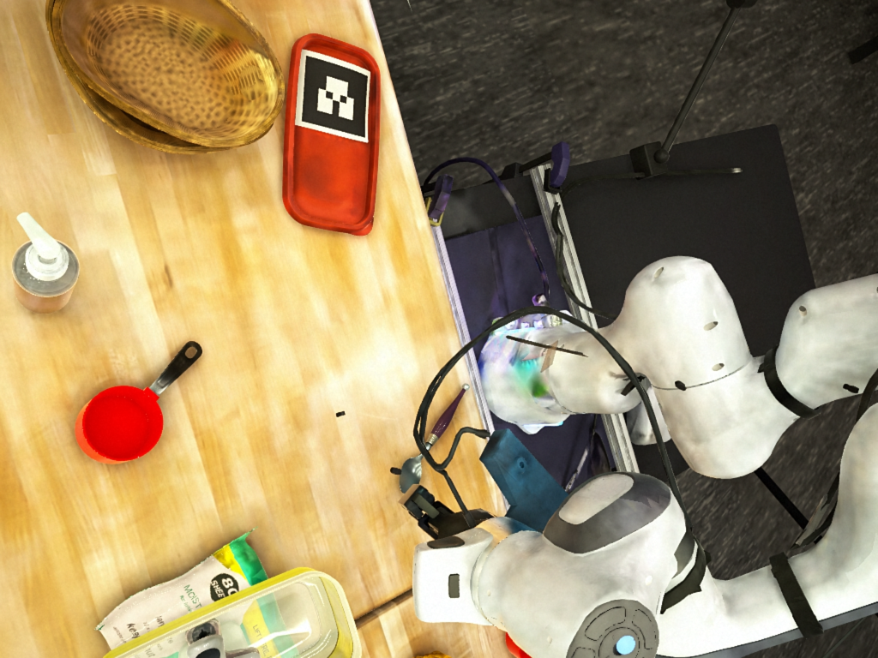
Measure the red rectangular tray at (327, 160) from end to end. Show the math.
Actual size ≈ 24.4 cm
Edges: (326, 229), (337, 39)
Size in pixels = √((337 − 326)² + (229 − 39)²) = 190 px
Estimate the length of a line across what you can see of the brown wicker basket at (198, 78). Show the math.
Actual size ≈ 19.5 cm
Edges: (76, 73), (282, 73)
Size in pixels = 282 − 76 = 206 px
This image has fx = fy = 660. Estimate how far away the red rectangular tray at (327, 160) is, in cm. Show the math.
Depth = focal length × actual size ÷ size in pixels = 660 × 24.4 ÷ 190 = 84.8 cm
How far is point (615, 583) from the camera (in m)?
0.47
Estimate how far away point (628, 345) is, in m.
0.73
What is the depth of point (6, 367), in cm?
62.3
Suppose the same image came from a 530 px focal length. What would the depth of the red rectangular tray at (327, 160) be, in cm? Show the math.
Depth = focal length × actual size ÷ size in pixels = 530 × 24.4 ÷ 190 = 68.1 cm
